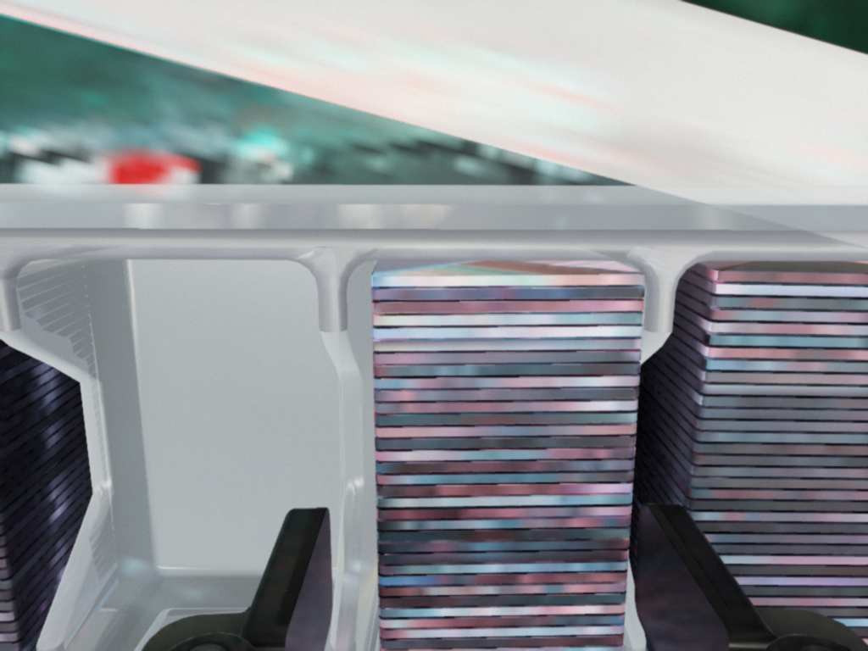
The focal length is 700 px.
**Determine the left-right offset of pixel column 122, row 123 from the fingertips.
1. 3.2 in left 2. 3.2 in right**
1. 3.2 in left

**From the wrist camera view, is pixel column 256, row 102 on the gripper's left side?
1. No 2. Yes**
2. Yes

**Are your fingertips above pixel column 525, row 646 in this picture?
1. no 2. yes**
2. yes

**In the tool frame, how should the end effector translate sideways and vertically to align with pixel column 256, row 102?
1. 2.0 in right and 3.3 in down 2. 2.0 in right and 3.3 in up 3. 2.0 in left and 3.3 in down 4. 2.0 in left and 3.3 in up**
4. 2.0 in left and 3.3 in up

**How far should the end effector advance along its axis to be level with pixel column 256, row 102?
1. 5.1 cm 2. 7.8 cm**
1. 5.1 cm

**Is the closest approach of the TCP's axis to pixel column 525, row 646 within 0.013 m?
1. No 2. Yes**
1. No

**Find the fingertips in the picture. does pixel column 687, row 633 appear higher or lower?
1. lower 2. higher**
1. lower

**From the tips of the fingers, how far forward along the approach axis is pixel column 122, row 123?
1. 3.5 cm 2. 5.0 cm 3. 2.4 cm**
2. 5.0 cm

